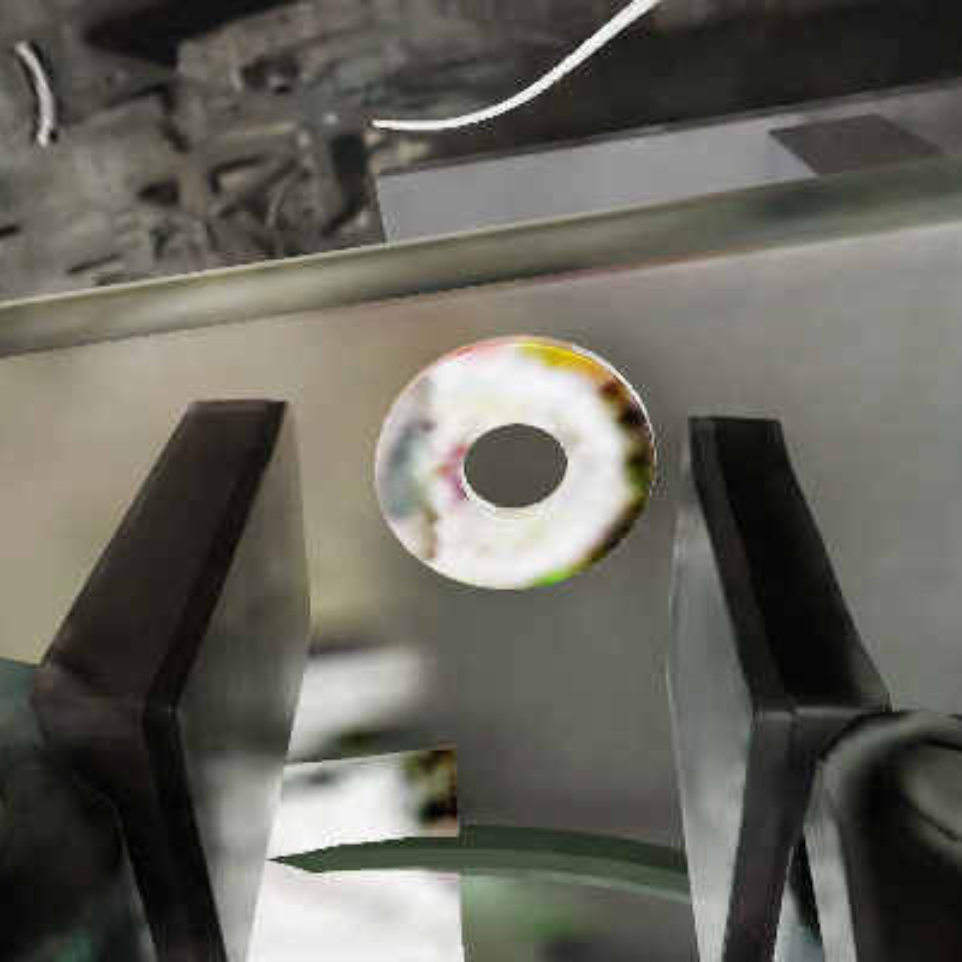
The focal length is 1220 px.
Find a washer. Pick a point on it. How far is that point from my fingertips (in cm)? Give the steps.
Where the fingertips would meet: pixel (479, 535), depth ≈ 9.3 cm
Washer: pixel (563, 520), depth ≈ 9.7 cm
Ahead = object depth - fingertip depth = 9.7 - 9.3 = 0.4 cm
Right of the fingertips ≈ 0.7 cm
Down from the fingertips ≈ -0.1 cm
Distance = √(ahead² + right² + down²) = √(0.4² + 0.7² + (-0.1)²) = 0.8 cm
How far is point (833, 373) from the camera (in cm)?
9.5
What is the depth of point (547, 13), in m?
0.874
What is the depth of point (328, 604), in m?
0.103
